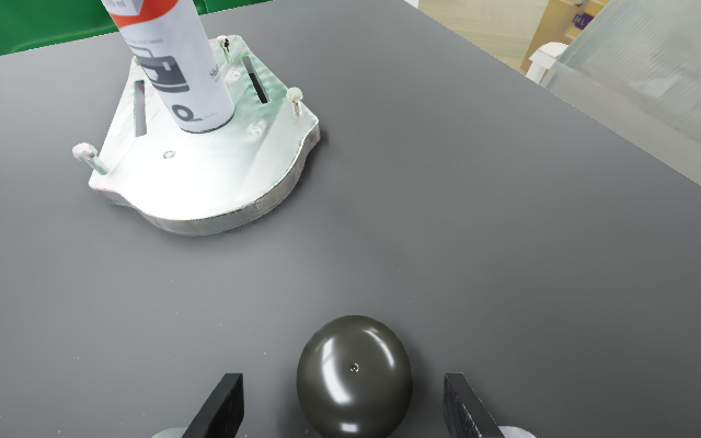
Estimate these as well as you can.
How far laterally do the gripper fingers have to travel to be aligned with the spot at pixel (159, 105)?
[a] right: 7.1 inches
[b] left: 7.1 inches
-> b
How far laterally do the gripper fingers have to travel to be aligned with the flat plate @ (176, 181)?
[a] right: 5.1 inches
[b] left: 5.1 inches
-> b
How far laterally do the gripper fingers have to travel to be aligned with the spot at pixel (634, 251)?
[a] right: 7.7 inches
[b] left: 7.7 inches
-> a
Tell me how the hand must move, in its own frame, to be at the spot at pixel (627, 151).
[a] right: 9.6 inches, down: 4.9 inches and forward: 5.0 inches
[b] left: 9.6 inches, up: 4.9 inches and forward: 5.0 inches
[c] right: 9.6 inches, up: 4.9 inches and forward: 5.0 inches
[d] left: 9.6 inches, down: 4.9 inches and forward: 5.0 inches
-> c
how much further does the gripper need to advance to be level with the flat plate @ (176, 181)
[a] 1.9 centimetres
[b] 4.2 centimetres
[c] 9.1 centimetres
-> c
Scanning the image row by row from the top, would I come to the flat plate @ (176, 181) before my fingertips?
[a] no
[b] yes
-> b
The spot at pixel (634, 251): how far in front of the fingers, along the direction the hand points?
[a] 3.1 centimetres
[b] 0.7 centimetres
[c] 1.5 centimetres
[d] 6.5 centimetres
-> d
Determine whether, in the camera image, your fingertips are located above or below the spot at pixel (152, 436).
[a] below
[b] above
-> b
